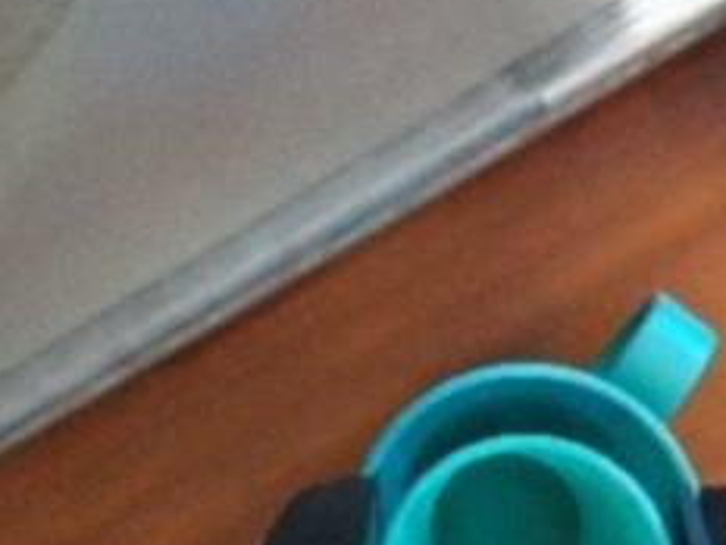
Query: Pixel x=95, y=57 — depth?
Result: Approximately 97 millimeters
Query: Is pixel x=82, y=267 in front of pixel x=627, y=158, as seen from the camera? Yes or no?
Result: Yes
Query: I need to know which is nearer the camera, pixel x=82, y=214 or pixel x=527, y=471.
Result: Pixel x=82, y=214
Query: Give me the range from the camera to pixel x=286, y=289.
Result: Approximately 245 millimeters
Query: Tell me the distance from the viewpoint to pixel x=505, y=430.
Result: Approximately 238 millimeters
